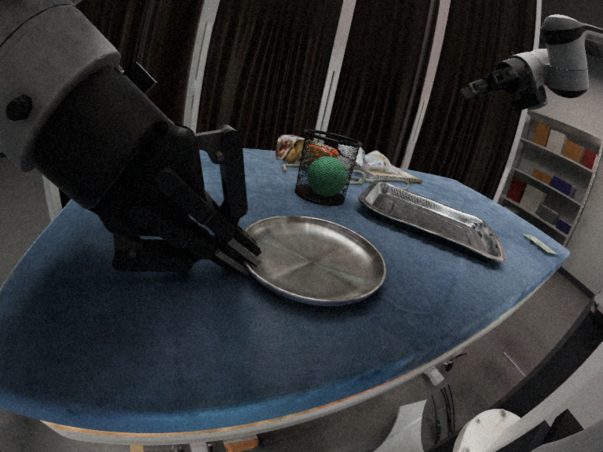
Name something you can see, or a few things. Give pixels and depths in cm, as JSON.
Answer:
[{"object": "white snack bag", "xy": [383, 163], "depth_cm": 62.1}, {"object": "round dish", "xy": [310, 270], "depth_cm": 23.0}, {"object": "braided cord", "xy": [370, 180], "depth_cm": 55.0}, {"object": "rectangular metal tray", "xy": [468, 227], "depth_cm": 43.6}, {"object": "black mesh pen cup", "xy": [338, 201], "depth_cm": 39.3}]

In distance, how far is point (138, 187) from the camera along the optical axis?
131 mm

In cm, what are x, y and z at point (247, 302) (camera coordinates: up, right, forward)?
(-5.6, -3.9, 18.1)

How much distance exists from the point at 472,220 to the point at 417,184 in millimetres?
256

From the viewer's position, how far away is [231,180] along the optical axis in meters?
0.156

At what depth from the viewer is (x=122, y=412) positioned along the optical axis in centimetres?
8.6

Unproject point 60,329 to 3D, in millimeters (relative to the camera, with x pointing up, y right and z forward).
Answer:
(-68, -159, 108)

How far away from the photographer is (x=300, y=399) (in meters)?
0.128

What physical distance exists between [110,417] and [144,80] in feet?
0.719

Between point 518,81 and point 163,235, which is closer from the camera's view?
point 163,235

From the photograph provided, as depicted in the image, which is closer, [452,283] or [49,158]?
[49,158]

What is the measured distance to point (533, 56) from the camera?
31.0cm

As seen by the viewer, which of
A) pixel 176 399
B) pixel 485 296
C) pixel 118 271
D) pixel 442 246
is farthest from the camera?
pixel 442 246

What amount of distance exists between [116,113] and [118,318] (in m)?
0.127

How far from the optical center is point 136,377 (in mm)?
105

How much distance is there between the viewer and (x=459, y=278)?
0.264 meters

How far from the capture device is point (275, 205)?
1.135 feet

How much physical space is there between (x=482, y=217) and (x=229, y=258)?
0.616m
